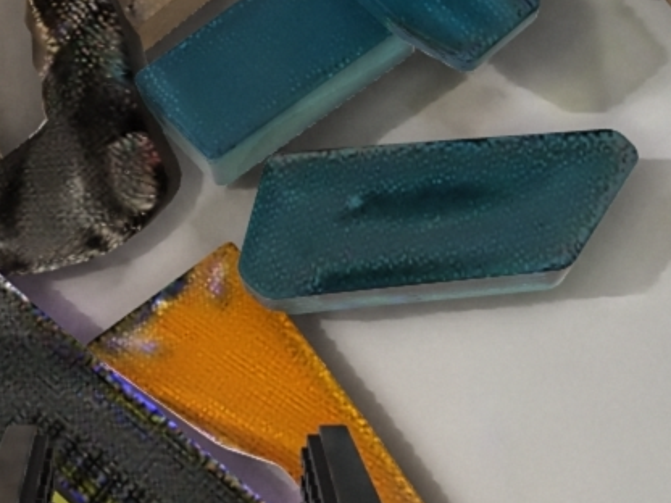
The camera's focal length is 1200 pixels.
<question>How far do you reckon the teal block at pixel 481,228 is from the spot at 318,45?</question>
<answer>68 millimetres</answer>
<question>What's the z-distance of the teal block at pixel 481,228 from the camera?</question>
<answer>326 millimetres</answer>
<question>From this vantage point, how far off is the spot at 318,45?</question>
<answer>339 millimetres</answer>
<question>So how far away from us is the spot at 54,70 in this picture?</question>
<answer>339 millimetres</answer>
